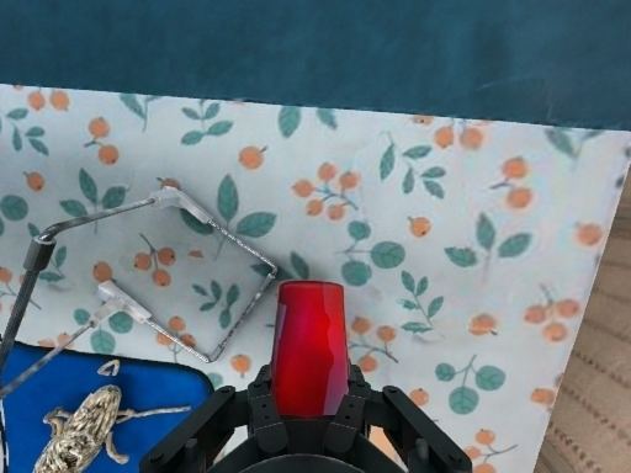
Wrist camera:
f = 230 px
- Give an estimate of the distance between the metal rack @ [35, 254] and the spot at pixel [375, 383]. Say it as you would aloud.
- Three hundred six millimetres.
- Determine the additional camera distance of the spot at pixel [58, 129] over the metal rack @ [35, 254]. Say it as you would aloud.
- One hundred thirty-seven millimetres.
- I need to know: is the spot at pixel [375, 383] nearer the camera than the spot at pixel [328, 375] is? (yes/no)
- No.
